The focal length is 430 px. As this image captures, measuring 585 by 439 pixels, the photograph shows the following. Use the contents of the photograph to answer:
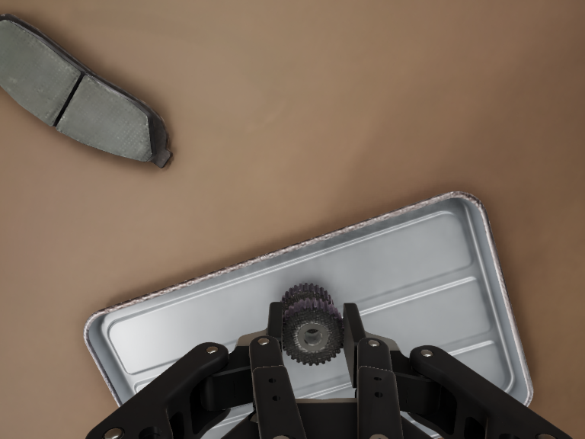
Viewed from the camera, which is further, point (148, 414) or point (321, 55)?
point (321, 55)

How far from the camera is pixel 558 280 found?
0.819 feet

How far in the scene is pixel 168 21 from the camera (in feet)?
0.719

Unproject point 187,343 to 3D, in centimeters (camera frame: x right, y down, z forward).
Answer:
(-6.4, 7.5, 25.7)

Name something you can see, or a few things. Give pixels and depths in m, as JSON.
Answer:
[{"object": "black gear", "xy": [308, 343], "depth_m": 0.207}]

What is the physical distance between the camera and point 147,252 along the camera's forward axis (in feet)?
0.815

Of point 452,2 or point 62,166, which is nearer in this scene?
point 452,2

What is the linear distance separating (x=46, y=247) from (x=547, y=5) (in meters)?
0.302

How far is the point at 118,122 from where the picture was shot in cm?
21.9

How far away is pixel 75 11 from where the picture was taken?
0.717 ft

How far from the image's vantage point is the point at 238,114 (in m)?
0.230

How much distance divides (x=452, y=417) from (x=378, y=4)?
7.56 inches

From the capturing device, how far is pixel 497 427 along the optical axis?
122 millimetres

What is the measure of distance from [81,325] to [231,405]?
0.479ft

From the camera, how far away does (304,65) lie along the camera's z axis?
22.3 centimetres

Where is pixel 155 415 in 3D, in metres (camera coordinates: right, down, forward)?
(-0.040, 0.057, 0.123)

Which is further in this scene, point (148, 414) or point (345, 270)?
point (345, 270)

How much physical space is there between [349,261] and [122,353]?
0.488 feet
